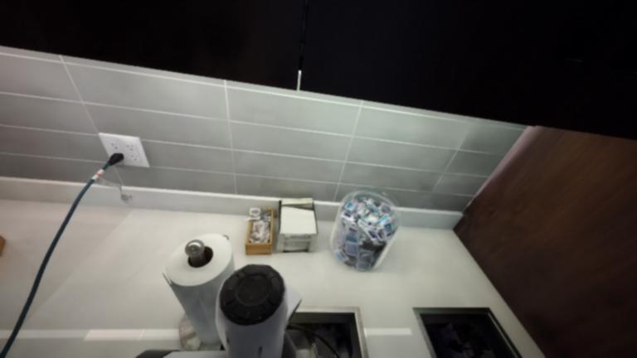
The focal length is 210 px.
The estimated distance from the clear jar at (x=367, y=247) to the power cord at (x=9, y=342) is 85 cm.
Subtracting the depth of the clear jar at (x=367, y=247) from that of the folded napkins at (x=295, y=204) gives 15 cm.
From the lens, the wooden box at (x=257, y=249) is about 72 cm away.
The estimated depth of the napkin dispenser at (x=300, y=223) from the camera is 76 cm.
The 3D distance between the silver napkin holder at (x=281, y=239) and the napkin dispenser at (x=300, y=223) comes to 9 cm.
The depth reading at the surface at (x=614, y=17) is 24 cm.
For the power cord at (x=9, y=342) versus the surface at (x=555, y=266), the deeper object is the surface at (x=555, y=266).
